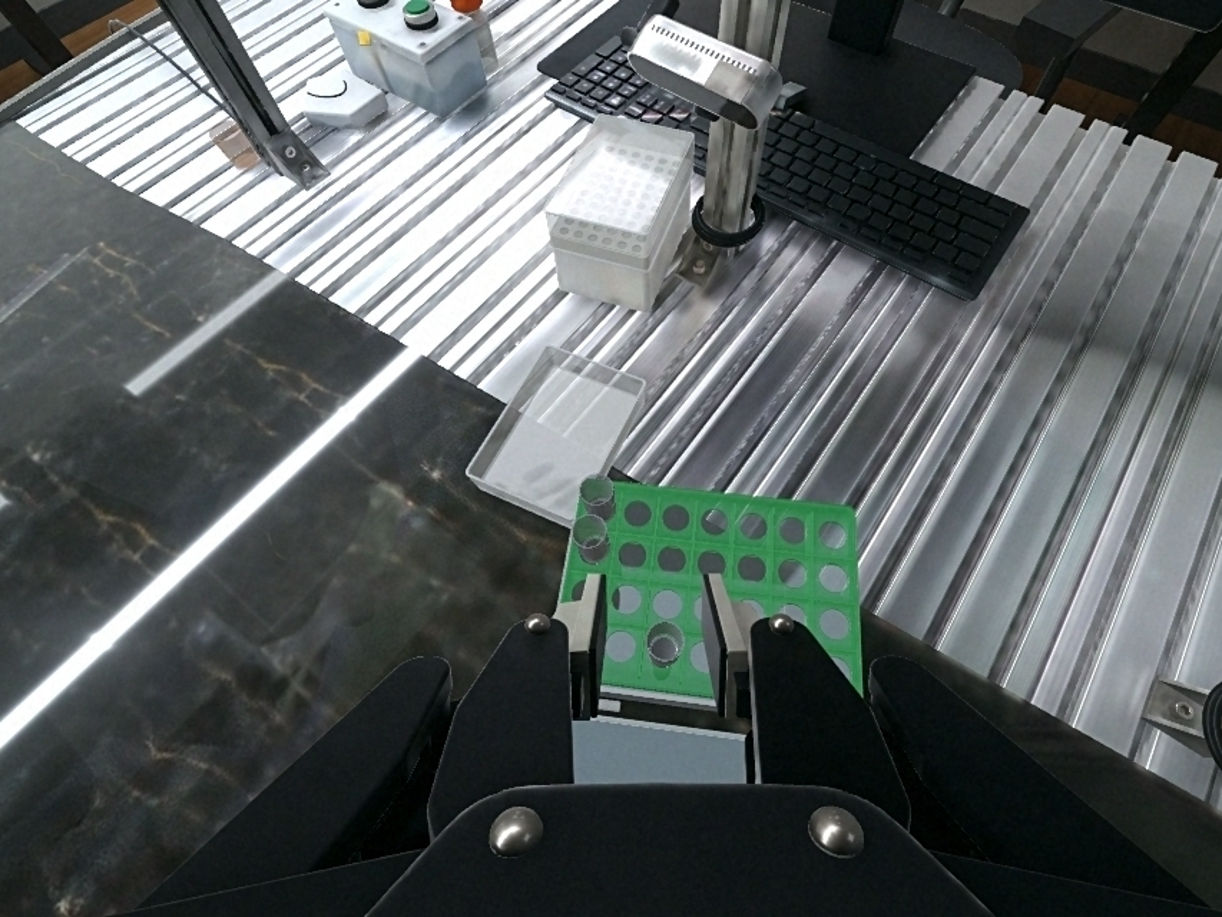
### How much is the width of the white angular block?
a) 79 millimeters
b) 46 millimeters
a

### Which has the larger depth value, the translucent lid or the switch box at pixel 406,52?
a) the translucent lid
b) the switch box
b

